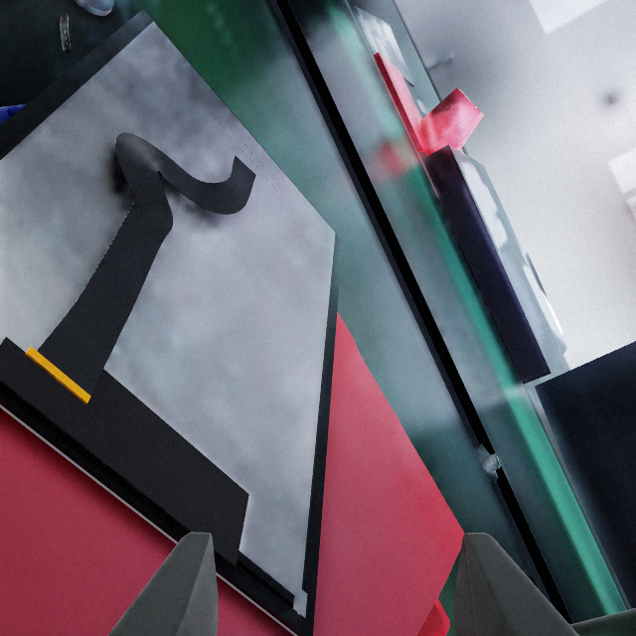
Of the two, the display panel at [122, 218] and the point at [223, 60], which is closest to the camera?
the display panel at [122, 218]

The point at [76, 56] — depth?
about 15.4 inches

The point at [352, 275] or the point at [507, 459], farther from camera?
the point at [507, 459]

What is the direct line distance between the point at [154, 290] and the display panel at [122, 218]?
about 1.0 inches

Find the difference in distance from the camera, the point at [7, 36] versus the point at [84, 154].
about 4.7 inches

